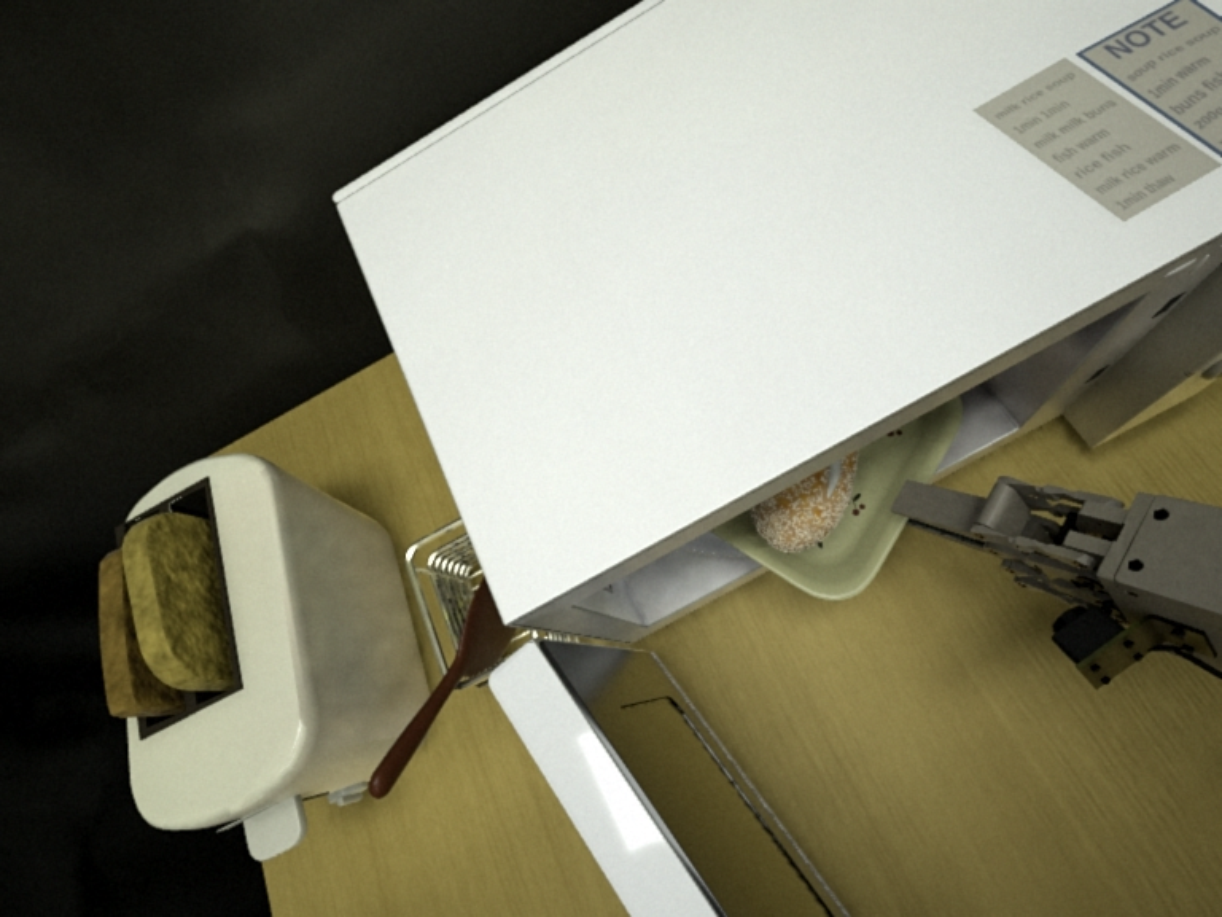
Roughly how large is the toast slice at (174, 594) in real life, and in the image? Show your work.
True size ~ 10.8 cm
Edge pixels: (162, 512), (189, 690)
Apparent size = sqrt((189 - 162)**2 + (690 - 512)**2) = 180 px
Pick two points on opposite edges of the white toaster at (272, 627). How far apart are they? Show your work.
True size ~ 24.2 cm
Edge pixels: (262, 457), (286, 850)
Apparent size = sqrt((286 - 262)**2 + (850 - 457)**2) = 394 px
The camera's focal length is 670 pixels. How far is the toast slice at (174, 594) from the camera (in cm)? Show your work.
Distance from the camera = focal length * true size / apparent size = 670 * 10.8 / 180 = 40.2 cm
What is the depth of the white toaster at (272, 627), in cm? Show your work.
Distance from the camera = focal length * true size / apparent size = 670 * 24.2 / 394 = 41.2 cm
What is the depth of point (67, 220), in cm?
42.1
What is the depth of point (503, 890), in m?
0.480
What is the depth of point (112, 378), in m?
0.536
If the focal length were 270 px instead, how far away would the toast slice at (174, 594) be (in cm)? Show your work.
Distance from the camera = focal length * true size / apparent size = 270 * 10.8 / 180 = 16.2 cm
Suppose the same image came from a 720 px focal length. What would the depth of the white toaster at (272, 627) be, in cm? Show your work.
Distance from the camera = focal length * true size / apparent size = 720 * 24.2 / 394 = 44.2 cm
